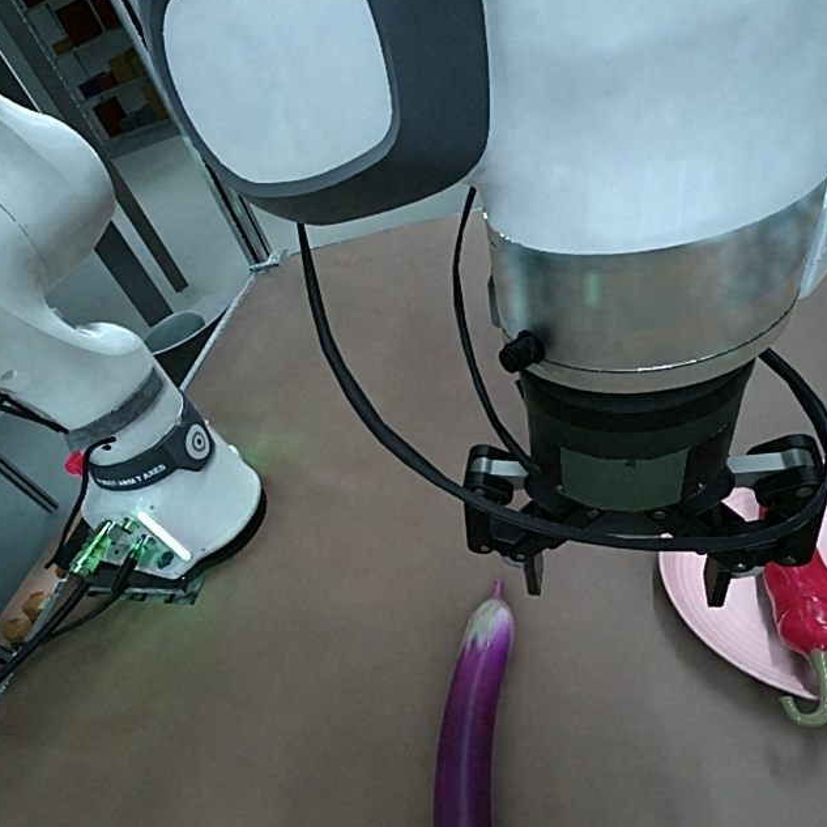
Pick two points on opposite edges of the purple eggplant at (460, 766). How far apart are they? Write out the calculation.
Real size ≈ 3.8 cm
Edges: (435, 765), (492, 769)
Size in pixels = √((492 - 435)² + (769 - 765)²) = 57 px
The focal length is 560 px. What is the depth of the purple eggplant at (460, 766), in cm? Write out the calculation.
Distance = focal length · real size / size in pixels = 560 · 3.8 / 57 = 37.3 cm
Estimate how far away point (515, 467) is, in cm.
26.5
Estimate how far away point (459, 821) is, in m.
0.355
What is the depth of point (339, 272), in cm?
98.9
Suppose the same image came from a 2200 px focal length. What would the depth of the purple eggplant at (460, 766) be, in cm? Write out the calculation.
Distance = focal length · real size / size in pixels = 2200 · 3.8 / 57 = 146.7 cm
